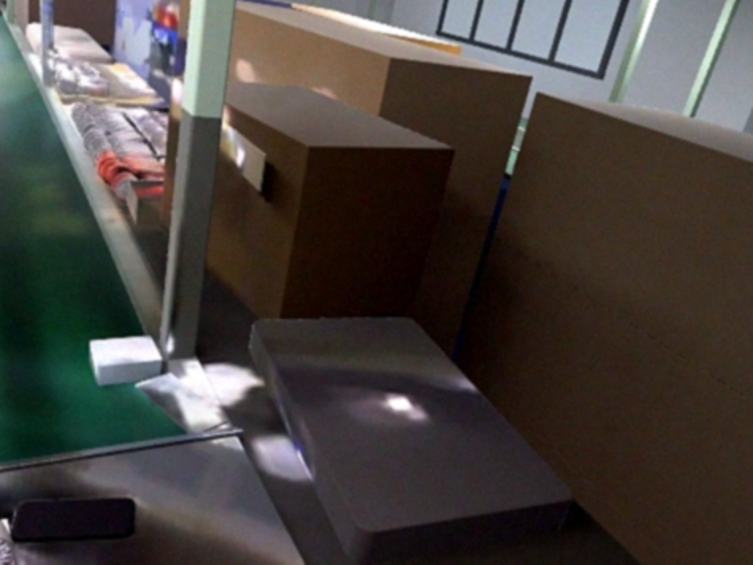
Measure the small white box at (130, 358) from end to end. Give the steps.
Real span ≈ 10.4 cm
Endpoints: (90, 363), (161, 355)
Span in the image = √((161 − 90)² + (363 − 355)²) = 71 px
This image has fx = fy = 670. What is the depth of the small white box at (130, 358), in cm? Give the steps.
Distance from the camera = focal length × real span / span in the image = 670 × 10.4 / 71 = 98.1 cm
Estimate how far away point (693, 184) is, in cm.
133.2
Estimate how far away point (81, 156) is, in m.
1.977
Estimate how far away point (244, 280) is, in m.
1.281
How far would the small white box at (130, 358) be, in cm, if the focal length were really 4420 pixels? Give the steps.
Distance from the camera = focal length × real span / span in the image = 4420 × 10.4 / 71 = 647.4 cm
